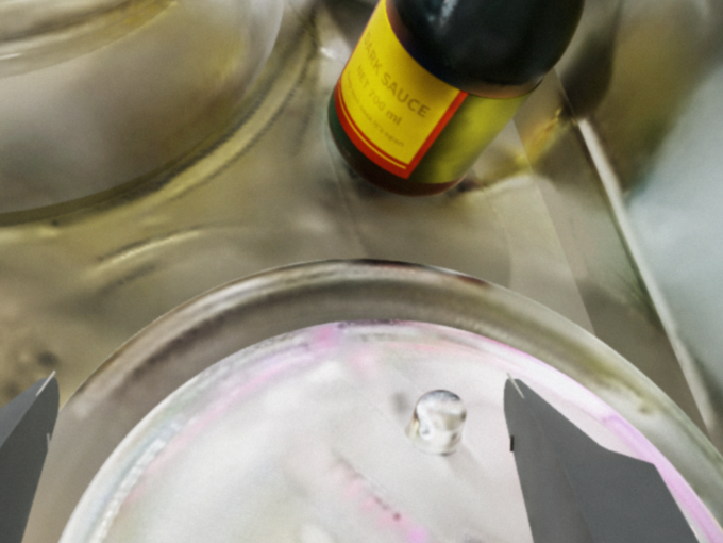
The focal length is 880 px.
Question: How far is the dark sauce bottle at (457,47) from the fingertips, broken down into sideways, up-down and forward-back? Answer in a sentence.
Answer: In the tool frame, the dark sauce bottle is offset from the fingertips by 76 mm to the right, 3 mm up and 265 mm forward.

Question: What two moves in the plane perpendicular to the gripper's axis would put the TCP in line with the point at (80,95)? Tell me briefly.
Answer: You'd move 91 mm to the left and 15 mm down.

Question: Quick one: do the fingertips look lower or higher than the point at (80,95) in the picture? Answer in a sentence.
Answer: In the picture, the fingertips appear lower than the point at (80,95).

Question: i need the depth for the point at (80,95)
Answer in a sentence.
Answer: The camera sees the point at (80,95) at a depth of 386 mm.

